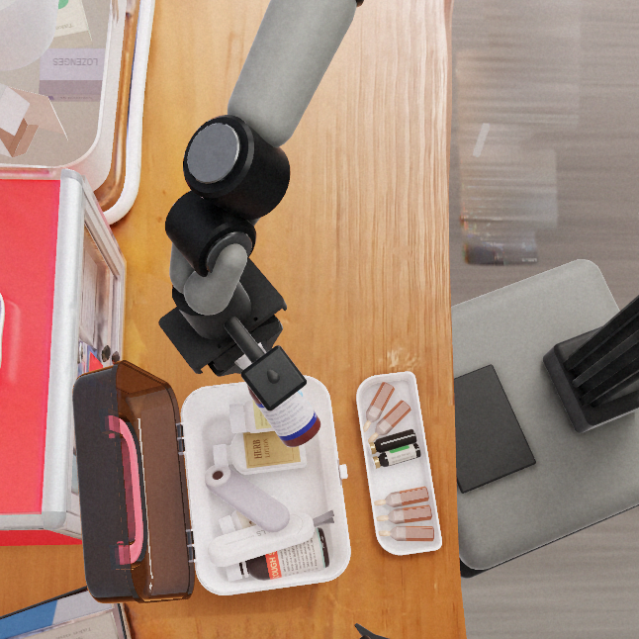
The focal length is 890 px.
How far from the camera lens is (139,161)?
44.63 inches

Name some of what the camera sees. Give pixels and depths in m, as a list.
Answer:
- dark brown bottle [264,564]: 0.959 m

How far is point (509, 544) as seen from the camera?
1.54 meters

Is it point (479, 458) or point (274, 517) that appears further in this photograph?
point (479, 458)

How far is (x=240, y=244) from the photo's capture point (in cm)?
71.1

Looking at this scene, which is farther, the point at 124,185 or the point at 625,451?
the point at 625,451

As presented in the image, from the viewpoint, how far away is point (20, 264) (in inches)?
33.09

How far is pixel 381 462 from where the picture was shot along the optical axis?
102.9 centimetres

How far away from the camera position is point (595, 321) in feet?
5.49

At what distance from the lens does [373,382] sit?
42.07 inches

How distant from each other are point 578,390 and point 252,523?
779 millimetres

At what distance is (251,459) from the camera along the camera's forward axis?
1.01 m

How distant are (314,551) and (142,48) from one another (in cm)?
66.8

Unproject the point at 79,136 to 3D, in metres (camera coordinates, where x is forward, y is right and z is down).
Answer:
(1.109, -0.287, -0.219)

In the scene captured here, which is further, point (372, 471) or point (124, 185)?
point (124, 185)

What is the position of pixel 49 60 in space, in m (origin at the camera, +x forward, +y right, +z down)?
(1.119, -0.324, -0.309)

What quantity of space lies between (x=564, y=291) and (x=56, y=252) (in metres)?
1.10
